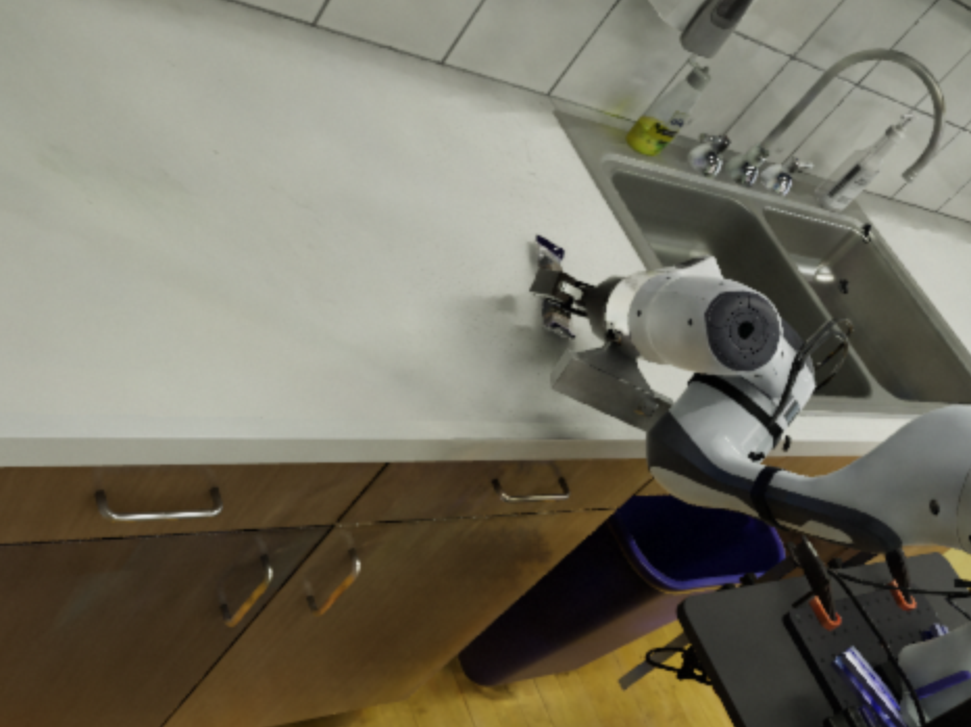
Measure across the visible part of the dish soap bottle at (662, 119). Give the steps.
True size ≈ 12.8 cm
Opposite edges: (636, 151), (691, 86)
Size in pixels = sqrt((691 - 636)^2 + (151 - 86)^2) = 85 px
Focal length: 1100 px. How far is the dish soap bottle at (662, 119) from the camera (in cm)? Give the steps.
Depth = focal length * true size / size in pixels = 1100 * 12.8 / 85 = 165.6 cm
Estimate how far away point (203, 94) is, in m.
1.139
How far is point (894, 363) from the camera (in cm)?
204.0
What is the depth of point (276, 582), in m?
1.186
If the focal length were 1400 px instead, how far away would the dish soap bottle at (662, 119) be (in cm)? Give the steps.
Depth = focal length * true size / size in pixels = 1400 * 12.8 / 85 = 210.8 cm
